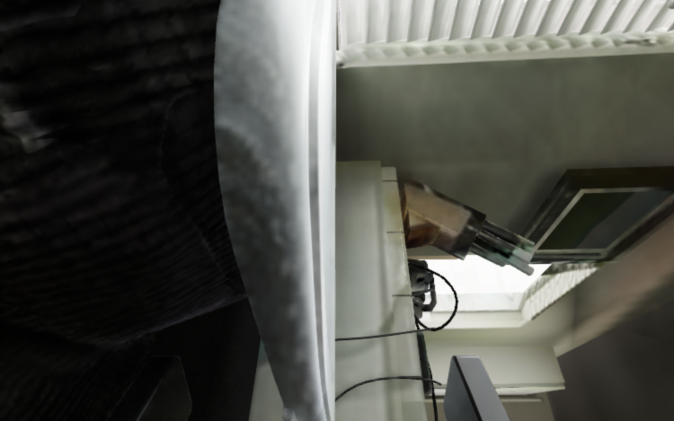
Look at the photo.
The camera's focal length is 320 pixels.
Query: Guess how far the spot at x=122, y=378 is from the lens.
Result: ~35.8 centimeters
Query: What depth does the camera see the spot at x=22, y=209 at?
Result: ~14.6 centimeters
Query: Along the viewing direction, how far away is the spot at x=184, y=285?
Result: ~26.8 centimeters
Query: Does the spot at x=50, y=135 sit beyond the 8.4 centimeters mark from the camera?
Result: yes
